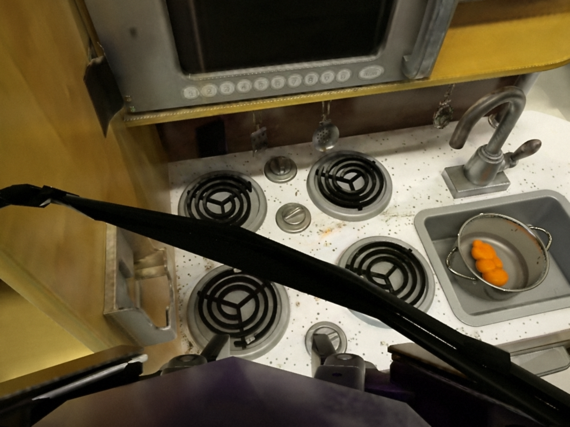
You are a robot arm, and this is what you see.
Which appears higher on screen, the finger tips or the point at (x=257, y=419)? The finger tips.
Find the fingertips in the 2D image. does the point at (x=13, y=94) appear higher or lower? Higher.
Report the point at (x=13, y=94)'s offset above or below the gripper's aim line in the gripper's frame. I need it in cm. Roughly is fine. Up by 11 cm.
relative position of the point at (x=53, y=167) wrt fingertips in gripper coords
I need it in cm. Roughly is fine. Left by 11 cm, up by 8 cm, forward by 4 cm.
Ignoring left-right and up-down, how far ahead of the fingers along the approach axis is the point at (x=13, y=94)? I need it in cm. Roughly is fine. 1 cm.
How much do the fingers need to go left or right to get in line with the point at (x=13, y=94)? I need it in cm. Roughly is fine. Left by 12 cm.
